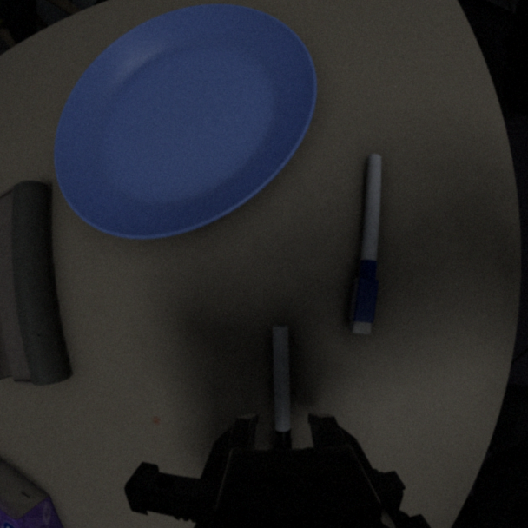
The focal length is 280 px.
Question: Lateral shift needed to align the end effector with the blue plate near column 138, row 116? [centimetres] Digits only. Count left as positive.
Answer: +10.4

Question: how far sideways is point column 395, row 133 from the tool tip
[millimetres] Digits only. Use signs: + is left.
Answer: -76

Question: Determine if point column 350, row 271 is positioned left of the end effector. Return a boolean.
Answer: False

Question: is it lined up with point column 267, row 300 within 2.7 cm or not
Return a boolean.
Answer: False

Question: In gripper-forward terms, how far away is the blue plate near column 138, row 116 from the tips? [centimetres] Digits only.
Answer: 1.7

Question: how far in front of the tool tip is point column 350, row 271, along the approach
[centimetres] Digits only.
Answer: 1.2

